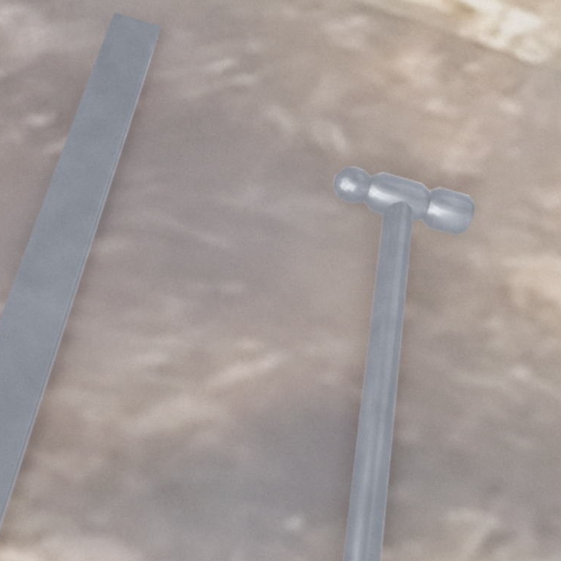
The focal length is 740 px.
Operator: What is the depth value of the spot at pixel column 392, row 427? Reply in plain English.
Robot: Relative to the camera, the spot at pixel column 392, row 427 sits at a depth of 0.295 meters.
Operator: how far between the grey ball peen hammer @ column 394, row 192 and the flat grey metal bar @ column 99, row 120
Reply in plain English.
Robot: Measured point to point, the grey ball peen hammer @ column 394, row 192 and the flat grey metal bar @ column 99, row 120 are 0.136 meters apart.
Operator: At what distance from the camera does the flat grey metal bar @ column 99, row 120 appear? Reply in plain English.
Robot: The camera sees the flat grey metal bar @ column 99, row 120 at a depth of 0.327 meters.
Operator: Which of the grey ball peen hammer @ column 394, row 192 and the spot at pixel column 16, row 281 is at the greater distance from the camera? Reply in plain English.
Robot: As for the grey ball peen hammer @ column 394, row 192 and the spot at pixel column 16, row 281, the farther away is the grey ball peen hammer @ column 394, row 192.
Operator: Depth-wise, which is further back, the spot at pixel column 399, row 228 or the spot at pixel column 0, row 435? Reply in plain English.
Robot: Between the spot at pixel column 399, row 228 and the spot at pixel column 0, row 435, the more distant from the lens is the spot at pixel column 399, row 228.
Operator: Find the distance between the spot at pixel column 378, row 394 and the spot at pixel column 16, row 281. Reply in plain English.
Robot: The spot at pixel column 378, row 394 and the spot at pixel column 16, row 281 sit about 0.149 meters from each other.
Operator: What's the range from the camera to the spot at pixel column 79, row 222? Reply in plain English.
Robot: In this image, the depth of the spot at pixel column 79, row 222 is roughly 0.304 meters.
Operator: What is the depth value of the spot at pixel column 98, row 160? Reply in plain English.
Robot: The depth of the spot at pixel column 98, row 160 is 0.318 meters.
